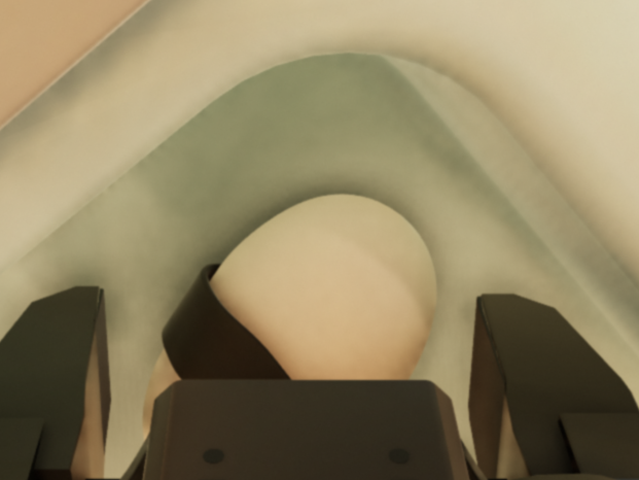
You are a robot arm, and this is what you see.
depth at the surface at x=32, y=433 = 148mm.
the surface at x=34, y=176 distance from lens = 138mm.
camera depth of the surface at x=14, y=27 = 125mm.
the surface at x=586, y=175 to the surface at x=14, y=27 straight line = 65mm.
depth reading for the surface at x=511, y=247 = 204mm.
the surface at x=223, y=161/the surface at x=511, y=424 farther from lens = The surface at x=223, y=161.
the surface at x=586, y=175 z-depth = 142mm.
